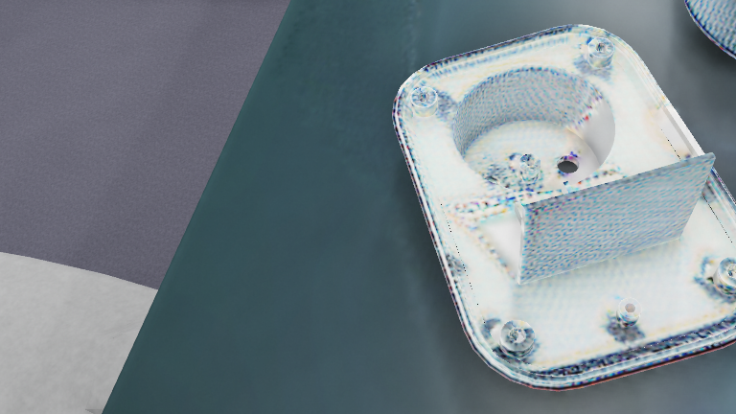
how far away is the white housing near x=644, y=259 from the camera in this shot
In meters, please. Tell me briefly.
Its depth is about 0.146 m.
From where the camera is, is the spot at pixel x=506, y=350 the more distant one compared to the spot at pixel x=643, y=84? Yes or no?
No.
How far would I have to move to get from the spot at pixel x=465, y=229 to the white housing near x=644, y=259 in a straight line? In meters, please. Tell me briefly.
I'd say 0.034 m.
I want to know how far the spot at pixel x=91, y=219 is from the camera. In meters, please. Tell me briefly.
That's 1.135 m.
Range to the spot at pixel x=264, y=340? In meters, please. Tell me briefly.
That's 0.171 m.
Which is closer to where the photo was taken from, the spot at pixel x=465, y=229 or the spot at pixel x=644, y=18? Tell me briefly.
The closer one is the spot at pixel x=465, y=229.
From where this photo was taken, how far away is the spot at pixel x=384, y=178? In meters, please. Tell me briefly.
Close to 0.191 m.
